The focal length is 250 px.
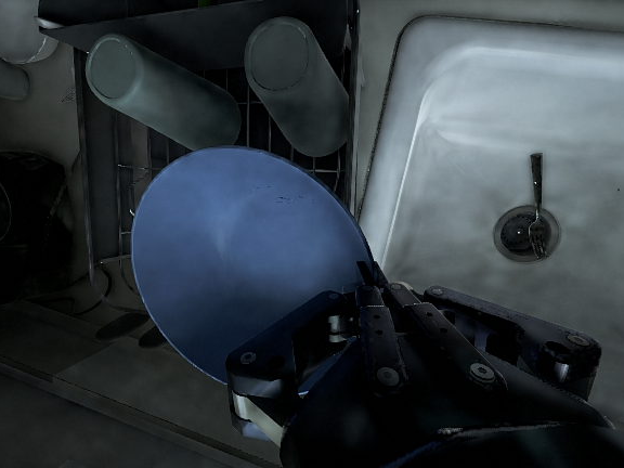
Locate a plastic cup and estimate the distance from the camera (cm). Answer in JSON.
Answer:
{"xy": [133, 74], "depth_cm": 21.2}

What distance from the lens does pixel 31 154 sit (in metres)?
0.469

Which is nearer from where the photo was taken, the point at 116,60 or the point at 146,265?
the point at 146,265

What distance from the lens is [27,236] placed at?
430mm

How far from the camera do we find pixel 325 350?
115 mm

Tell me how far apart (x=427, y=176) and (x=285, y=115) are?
0.383m

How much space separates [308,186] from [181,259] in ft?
0.392

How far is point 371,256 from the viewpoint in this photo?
0.423ft

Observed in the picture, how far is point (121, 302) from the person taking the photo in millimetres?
476

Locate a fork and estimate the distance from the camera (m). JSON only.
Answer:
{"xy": [535, 158], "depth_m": 0.438}

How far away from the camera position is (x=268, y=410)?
74 millimetres

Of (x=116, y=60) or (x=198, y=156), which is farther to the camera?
(x=116, y=60)

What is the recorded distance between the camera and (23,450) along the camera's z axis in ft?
1.043

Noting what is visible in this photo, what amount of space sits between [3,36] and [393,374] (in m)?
0.752

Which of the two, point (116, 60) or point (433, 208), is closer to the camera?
point (116, 60)

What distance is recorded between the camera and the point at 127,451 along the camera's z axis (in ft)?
1.086

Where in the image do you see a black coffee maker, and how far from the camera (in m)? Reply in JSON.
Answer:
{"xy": [8, 261], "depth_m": 0.414}

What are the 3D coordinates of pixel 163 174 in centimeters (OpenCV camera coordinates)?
(-8.7, -3.5, 15.5)

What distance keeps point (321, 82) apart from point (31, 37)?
0.589 metres

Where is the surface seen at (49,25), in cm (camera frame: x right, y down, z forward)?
(-25.0, -20.1, 25.8)
